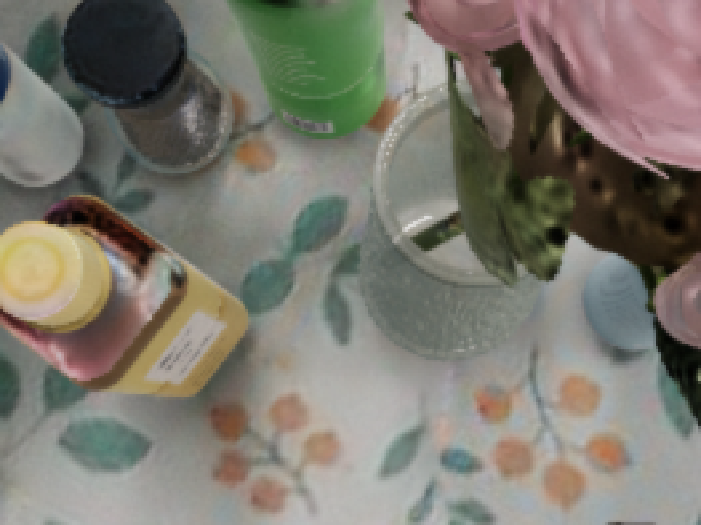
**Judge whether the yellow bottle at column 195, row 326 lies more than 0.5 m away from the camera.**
no

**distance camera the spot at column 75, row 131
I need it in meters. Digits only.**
0.490

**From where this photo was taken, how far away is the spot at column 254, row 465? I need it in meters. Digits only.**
0.473

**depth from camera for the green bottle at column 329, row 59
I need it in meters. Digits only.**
0.390

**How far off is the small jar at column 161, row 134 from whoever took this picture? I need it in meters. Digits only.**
0.445

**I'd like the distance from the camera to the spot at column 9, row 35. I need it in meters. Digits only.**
0.517

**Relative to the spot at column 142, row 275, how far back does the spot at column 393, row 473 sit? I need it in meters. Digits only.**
0.139

